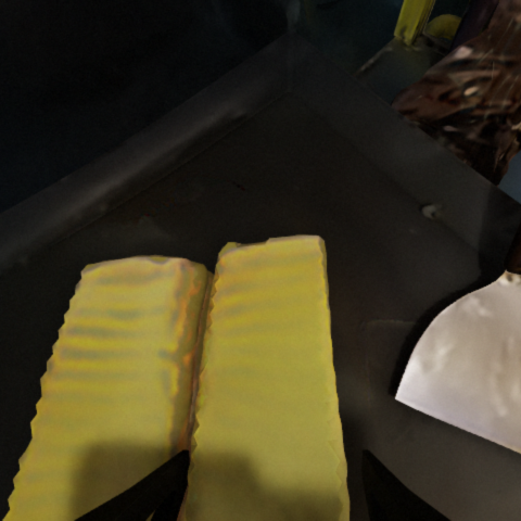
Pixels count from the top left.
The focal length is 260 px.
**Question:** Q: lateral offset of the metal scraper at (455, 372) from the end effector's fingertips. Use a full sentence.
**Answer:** Laterally, the metal scraper at (455, 372) lies away from the gripper tips by 10.3 cm to the right.

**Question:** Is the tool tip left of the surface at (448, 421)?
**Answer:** yes

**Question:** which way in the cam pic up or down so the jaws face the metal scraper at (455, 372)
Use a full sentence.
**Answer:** For the jaws to point directly at the metal scraper at (455, 372), the camera frame direction is up.

